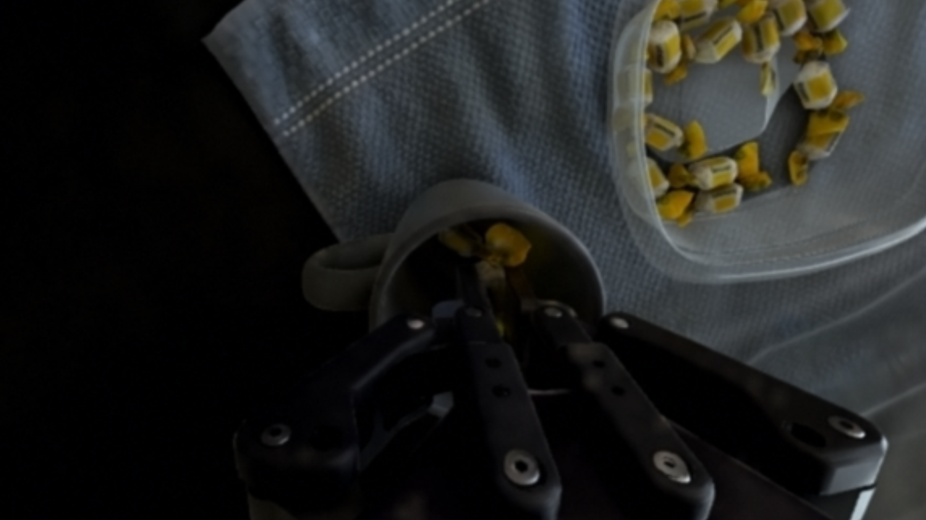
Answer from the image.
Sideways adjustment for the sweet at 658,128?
right by 10.6 centimeters
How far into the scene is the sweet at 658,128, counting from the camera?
22.8 centimeters
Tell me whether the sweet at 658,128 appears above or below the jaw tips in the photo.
above
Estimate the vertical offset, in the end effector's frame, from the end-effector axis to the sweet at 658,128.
up by 5.7 centimeters
